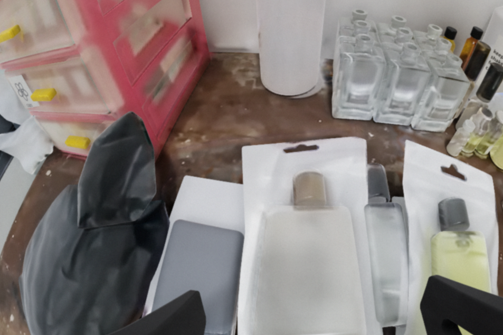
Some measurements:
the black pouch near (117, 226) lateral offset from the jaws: left by 105 mm
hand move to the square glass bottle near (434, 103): right by 110 mm, up by 57 mm, forward by 142 mm
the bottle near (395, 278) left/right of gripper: right
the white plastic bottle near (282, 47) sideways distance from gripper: left by 15 mm
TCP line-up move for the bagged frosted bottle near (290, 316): left by 8 mm, down by 31 mm
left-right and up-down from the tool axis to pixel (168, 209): left by 97 mm, down by 19 mm
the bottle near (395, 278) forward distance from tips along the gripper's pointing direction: 41 mm
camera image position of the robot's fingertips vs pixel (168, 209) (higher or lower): lower
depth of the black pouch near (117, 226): 125 mm
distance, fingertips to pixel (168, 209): 143 mm
